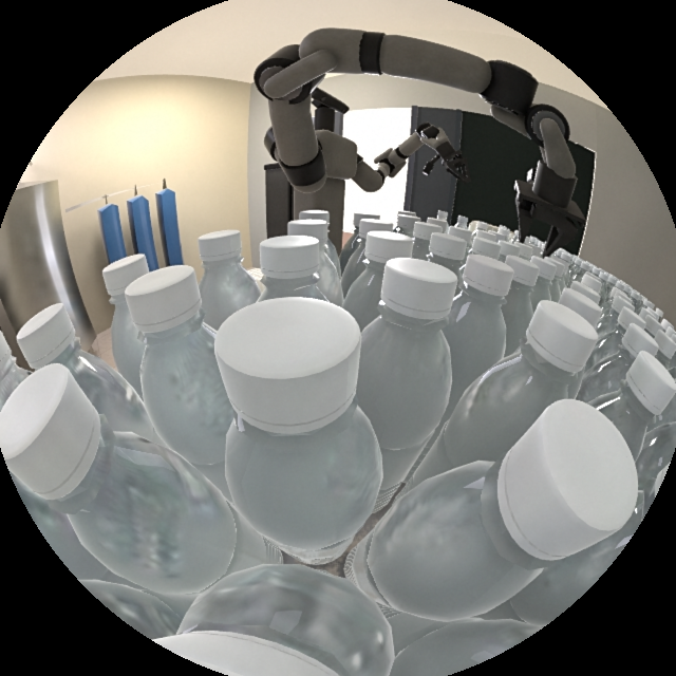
<question>Give me the depth of the water bottle @ [271, 376]. Tell me briefly.</question>
<answer>Roughly 3.4 centimeters from the viewpoint.</answer>
<question>The spot at [293, 559] — depth? Tell me briefly.</question>
<answer>14.3 centimeters, roughly.</answer>
<question>Can you tell how far the spot at [412, 294] is from the camera? Answer in a sentence.</question>
<answer>The camera is 7.8 centimeters from the spot at [412, 294].</answer>
<question>How far does the spot at [214, 454] lie from the point of view of this shot? Answer in a sentence.</question>
<answer>It's roughly 8.7 centimeters from the lens.</answer>
<question>Roughly how far is the spot at [293, 559] from the water bottle @ [271, 376] in the actual scene? Tell me briefly.</question>
<answer>21.2 centimeters or so.</answer>
<question>How far away from the viewer does the spot at [278, 245] sit? Answer in a sentence.</question>
<answer>The camera is 9.7 centimeters from the spot at [278, 245].</answer>
<question>The spot at [258, 303] or the spot at [372, 269]: which one is farther away from the camera? Answer in a sentence.</question>
<answer>It's the spot at [372, 269].</answer>
